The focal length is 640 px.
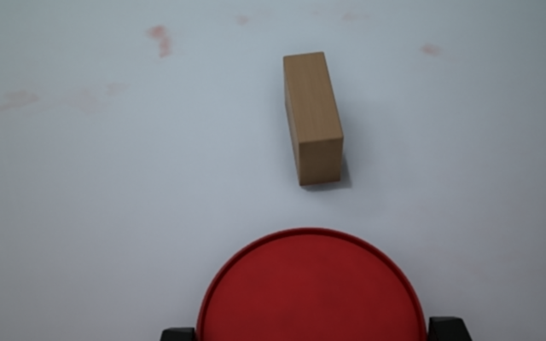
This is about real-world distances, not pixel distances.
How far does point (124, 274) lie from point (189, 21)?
0.448ft

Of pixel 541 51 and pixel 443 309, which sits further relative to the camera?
pixel 541 51

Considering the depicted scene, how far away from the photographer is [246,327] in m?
0.18

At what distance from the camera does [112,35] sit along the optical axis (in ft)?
1.03

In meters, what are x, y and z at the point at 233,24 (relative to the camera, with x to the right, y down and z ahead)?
(-0.019, -0.072, 0.315)

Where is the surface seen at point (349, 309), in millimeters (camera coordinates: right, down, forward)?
(21, 39, 180)

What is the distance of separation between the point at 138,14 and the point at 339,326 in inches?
8.15

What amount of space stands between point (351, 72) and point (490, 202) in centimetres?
8.7

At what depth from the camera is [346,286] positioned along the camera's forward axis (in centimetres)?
18.5

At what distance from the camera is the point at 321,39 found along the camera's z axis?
30.6cm

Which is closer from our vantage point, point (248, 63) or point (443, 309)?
point (443, 309)

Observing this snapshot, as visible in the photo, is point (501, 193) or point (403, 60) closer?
point (501, 193)

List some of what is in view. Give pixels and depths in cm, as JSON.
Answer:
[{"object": "wooden block", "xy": [310, 117], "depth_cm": 24.0}]

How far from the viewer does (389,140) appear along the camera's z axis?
0.27 metres

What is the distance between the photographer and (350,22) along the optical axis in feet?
1.02

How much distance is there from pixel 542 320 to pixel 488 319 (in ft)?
0.06

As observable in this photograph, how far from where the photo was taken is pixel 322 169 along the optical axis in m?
0.25

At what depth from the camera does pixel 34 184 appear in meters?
0.27
